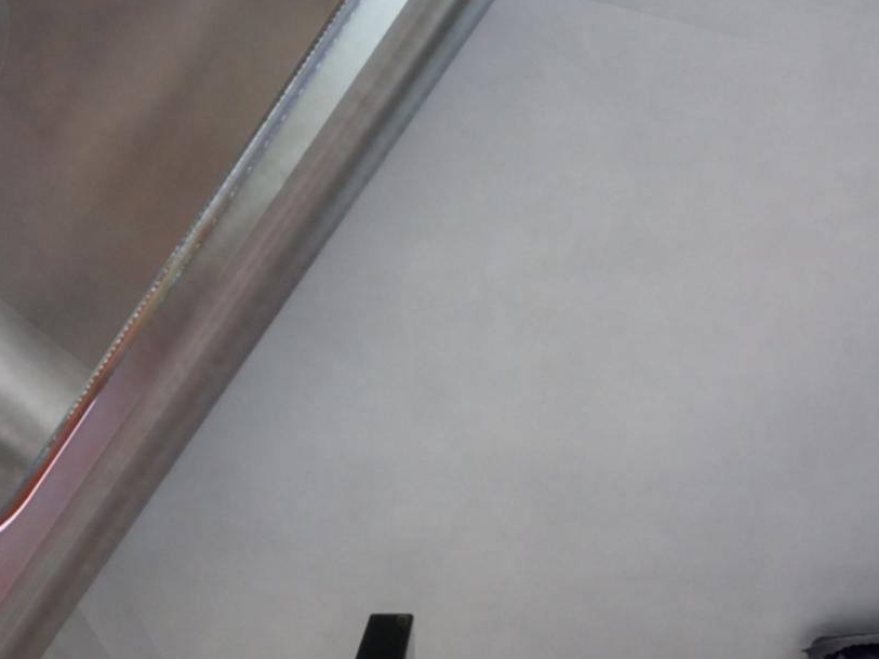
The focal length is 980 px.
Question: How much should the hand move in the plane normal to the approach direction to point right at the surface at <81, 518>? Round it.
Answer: Aligning the claw with the surface at <81, 518> in gripper coordinates takes 0.16 m to the left and 0.02 m down.

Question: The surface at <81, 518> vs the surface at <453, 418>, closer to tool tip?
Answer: The jaws are nearer to one of the surface at <81, 518> and the surface at <453, 418>, namely the surface at <453, 418>.

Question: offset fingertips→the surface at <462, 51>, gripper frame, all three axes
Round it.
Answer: To land the fingertips on the surface at <462, 51>, translate the gripper 0.04 m to the left, 0.11 m up and 0.13 m forward.

